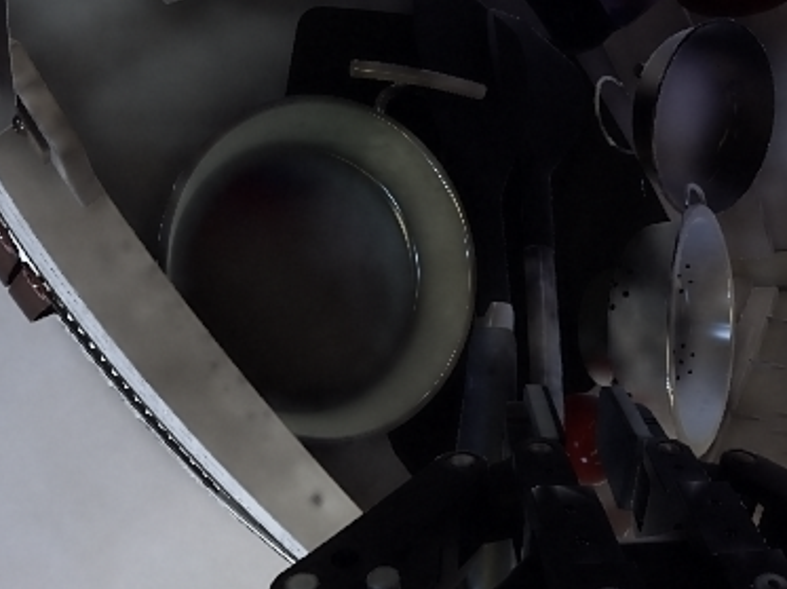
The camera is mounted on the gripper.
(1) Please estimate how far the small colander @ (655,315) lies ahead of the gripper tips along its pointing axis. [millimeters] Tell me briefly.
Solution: Still 19 millimeters.
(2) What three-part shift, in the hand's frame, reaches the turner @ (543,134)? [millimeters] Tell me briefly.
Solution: Go 1 millimeter left, 89 millimeters up and 69 millimeters forward.
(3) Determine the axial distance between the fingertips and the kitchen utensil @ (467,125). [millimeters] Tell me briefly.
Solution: 40 millimeters or so.
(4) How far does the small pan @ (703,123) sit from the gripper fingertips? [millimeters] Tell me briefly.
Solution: 161 millimeters away.
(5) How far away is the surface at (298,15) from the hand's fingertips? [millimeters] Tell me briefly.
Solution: Estimated at 159 millimeters.
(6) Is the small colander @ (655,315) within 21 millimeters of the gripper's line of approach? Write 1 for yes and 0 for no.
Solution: 0
